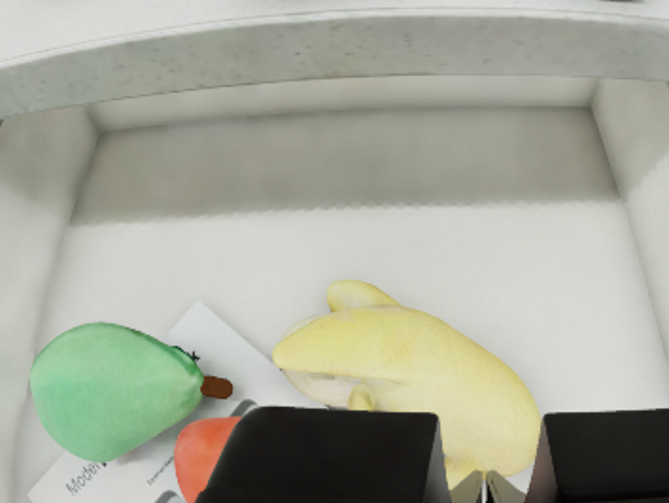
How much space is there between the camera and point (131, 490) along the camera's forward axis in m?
0.258

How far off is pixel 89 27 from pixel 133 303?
16.9 cm

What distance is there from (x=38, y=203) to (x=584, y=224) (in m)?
0.338

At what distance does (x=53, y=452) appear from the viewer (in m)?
0.277

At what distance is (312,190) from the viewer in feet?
1.137

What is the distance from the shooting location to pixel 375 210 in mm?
333

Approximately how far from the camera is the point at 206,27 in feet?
0.618

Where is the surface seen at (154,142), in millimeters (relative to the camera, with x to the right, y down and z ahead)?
(-132, -77, 388)

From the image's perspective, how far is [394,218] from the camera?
0.328 meters

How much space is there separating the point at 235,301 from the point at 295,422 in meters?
0.267

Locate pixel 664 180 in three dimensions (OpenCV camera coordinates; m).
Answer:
(0.170, -0.038, 0.255)

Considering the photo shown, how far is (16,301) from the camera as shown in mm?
298

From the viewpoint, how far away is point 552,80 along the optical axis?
0.344 m

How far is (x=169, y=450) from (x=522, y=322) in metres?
0.197

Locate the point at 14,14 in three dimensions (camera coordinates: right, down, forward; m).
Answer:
(-0.155, -0.108, 0.221)

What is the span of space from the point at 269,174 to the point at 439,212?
4.39 inches

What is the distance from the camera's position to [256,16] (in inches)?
7.35

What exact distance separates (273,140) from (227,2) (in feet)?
0.591
